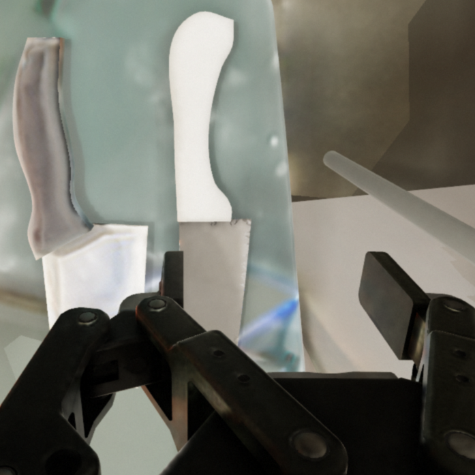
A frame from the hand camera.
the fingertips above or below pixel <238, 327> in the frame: Above.
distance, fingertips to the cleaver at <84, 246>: 17 centimetres.
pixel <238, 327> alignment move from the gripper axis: Right by 1 centimetre, then down by 12 centimetres.
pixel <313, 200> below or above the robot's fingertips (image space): Above.
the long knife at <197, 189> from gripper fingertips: 13 centimetres.
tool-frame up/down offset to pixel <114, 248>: Down by 5 centimetres.
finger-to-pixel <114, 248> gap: 16 centimetres.
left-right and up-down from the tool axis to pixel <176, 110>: Left by 4 centimetres, then up by 5 centimetres.
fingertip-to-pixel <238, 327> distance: 18 centimetres.
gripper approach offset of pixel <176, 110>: 12 centimetres.
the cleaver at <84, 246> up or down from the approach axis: Down.
